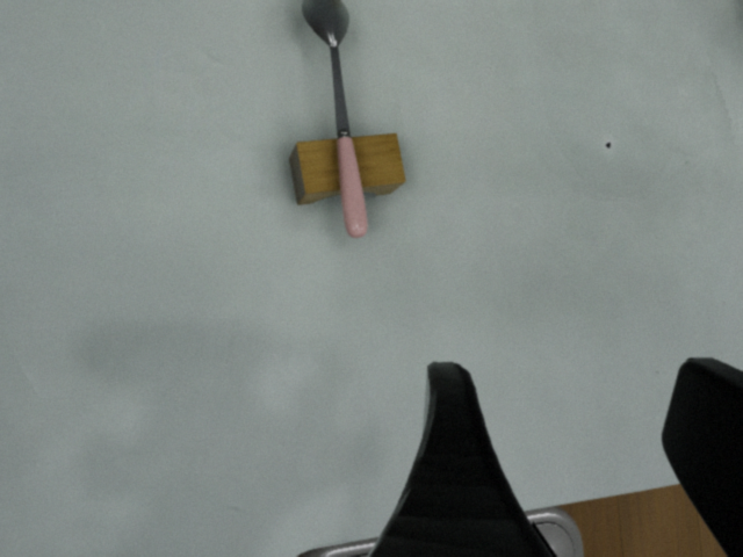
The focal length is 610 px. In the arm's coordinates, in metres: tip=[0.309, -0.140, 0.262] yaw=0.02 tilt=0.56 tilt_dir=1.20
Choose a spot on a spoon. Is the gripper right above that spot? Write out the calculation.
Spoon: at (323, 14)
Going straight down, the gripper lands at: (318, 359)
Gap right in the image ≈ -0.005 m
Gap up in the image ≈ 0.189 m
Image right, in the arm's axes = (cos(yaw), sin(yaw)) = (cos(0.02), sin(0.02)) = (1.000, 0.020)
Image up, in the arm's axes = (-sin(yaw), cos(yaw)) = (-0.020, 1.000)
Move = gap right * image right + gap up * image up = -0.005 * (1.000, 0.020) + 0.189 * (-0.020, 1.000) = (-0.009, 0.189) m
Target = tip + move = (0.309, -0.140) + (-0.009, 0.189) = (0.300, 0.049) m
Distance to move = sqrt((-0.009)^2 + 0.189^2) = 0.189 m
Lined up (within 0.02 m)? 0.189 >= 0.02, so no
